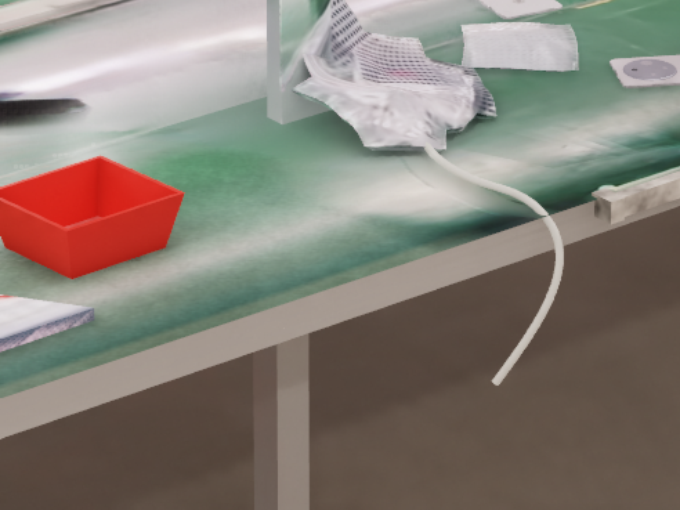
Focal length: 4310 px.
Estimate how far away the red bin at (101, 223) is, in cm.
390.1
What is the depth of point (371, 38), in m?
4.31
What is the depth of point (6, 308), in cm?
377.8
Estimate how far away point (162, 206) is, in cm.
390.1
